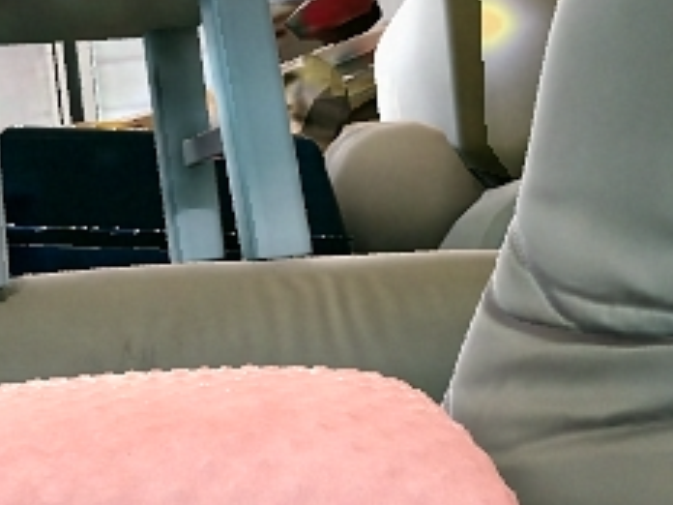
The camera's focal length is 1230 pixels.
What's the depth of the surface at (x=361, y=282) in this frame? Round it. The surface at (x=361, y=282) sits about 100 cm away.
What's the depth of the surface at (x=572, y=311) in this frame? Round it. The surface at (x=572, y=311) sits about 67 cm away.
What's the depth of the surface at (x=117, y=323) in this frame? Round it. The surface at (x=117, y=323) sits about 95 cm away.
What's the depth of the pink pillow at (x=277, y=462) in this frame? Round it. The pink pillow at (x=277, y=462) sits about 57 cm away.
